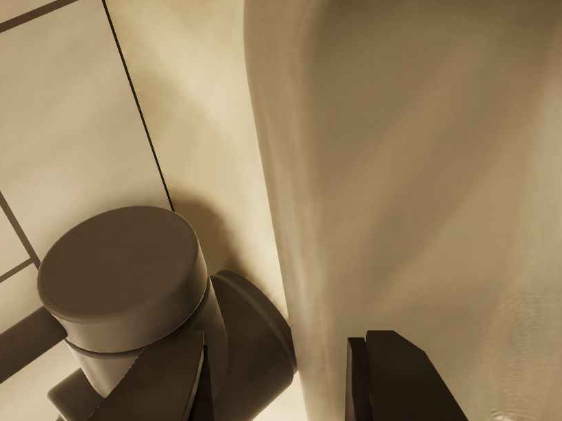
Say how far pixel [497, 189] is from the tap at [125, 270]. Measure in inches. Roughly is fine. Around 3 inches.
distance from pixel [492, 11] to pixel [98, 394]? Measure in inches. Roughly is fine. Around 4 inches.
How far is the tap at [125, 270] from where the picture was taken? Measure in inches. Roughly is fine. Around 5 inches.
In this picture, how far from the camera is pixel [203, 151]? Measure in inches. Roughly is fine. Around 5 inches.
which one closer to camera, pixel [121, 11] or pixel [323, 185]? Pixel [323, 185].
